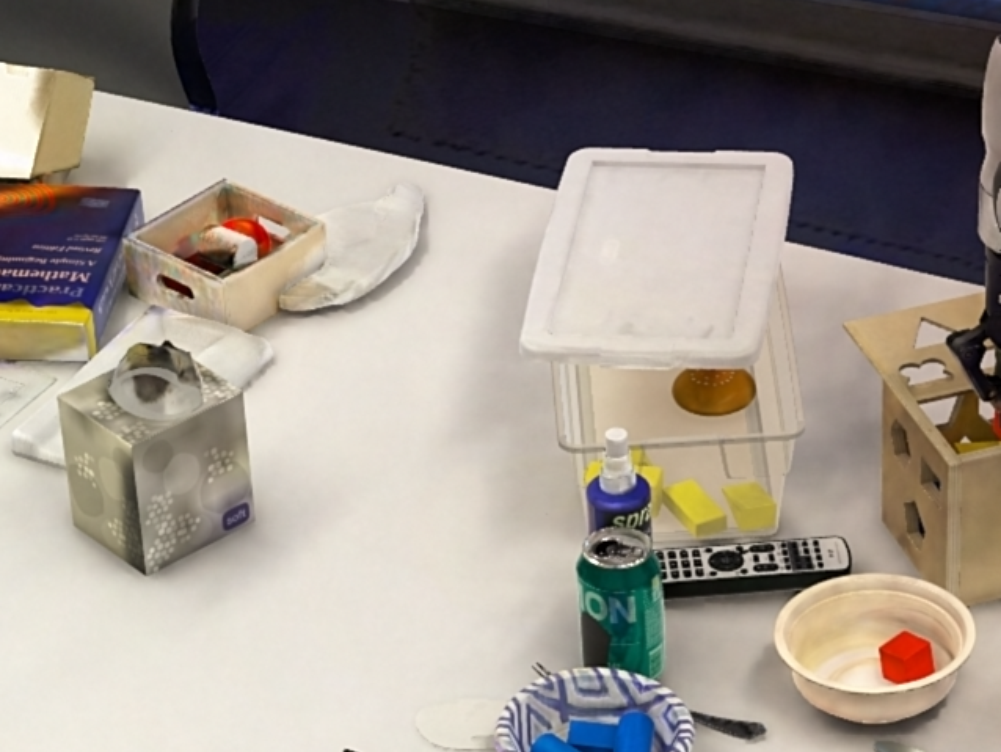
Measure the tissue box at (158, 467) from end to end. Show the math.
Actual size: about 18.3 cm
Opposite edges: (143, 344), (171, 563)
Size in pixels = sqrt((171 - 143)^2 + (563 - 344)^2) = 221 px
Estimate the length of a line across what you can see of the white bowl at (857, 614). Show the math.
Actual size: about 14.9 cm
Opposite edges: (777, 648), (974, 648)
Size in pixels = 974 - 777 = 197 px
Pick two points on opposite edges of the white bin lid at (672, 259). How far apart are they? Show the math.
Actual size: about 20.5 cm
Opposite edges: (539, 253), (779, 264)
Size in pixels = sqrt((779 - 539)^2 + (264 - 253)^2) = 240 px
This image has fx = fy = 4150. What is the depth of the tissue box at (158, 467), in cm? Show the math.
Distance from the camera = focal length * actual size / size in pixels = 4150 * 18.3 / 221 = 343.6 cm
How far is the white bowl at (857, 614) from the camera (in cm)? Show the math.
Distance from the camera = focal length * actual size / size in pixels = 4150 * 14.9 / 197 = 313.9 cm
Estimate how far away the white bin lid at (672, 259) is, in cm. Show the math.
Distance from the camera = focal length * actual size / size in pixels = 4150 * 20.5 / 240 = 354.5 cm
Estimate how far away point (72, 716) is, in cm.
330.9
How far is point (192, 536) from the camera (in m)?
3.46
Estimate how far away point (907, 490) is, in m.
3.34
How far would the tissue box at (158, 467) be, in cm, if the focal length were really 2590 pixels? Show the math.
Distance from the camera = focal length * actual size / size in pixels = 2590 * 18.3 / 221 = 214.5 cm
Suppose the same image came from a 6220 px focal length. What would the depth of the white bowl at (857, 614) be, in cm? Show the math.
Distance from the camera = focal length * actual size / size in pixels = 6220 * 14.9 / 197 = 470.4 cm
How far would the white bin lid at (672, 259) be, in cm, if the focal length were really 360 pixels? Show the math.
Distance from the camera = focal length * actual size / size in pixels = 360 * 20.5 / 240 = 30.8 cm
